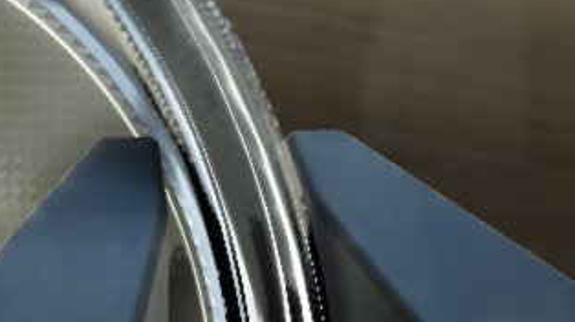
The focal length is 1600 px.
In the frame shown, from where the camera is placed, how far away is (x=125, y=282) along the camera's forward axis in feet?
0.27

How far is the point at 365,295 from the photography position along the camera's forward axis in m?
0.09

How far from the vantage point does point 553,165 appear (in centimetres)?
29.6

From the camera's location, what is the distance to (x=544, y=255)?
0.950 feet

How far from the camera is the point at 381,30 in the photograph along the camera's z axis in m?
0.30

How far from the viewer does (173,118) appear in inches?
3.67

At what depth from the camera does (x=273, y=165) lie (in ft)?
0.30

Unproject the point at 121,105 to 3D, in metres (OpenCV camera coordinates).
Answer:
(-0.013, -0.004, 0.123)

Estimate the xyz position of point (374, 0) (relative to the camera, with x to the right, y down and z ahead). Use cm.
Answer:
(1.6, -3.0, 30.5)

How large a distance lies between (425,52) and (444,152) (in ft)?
0.07

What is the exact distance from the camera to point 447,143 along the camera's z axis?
296mm

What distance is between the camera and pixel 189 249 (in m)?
0.12

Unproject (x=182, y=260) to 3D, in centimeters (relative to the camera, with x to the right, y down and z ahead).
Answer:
(-0.8, 0.8, 12.1)
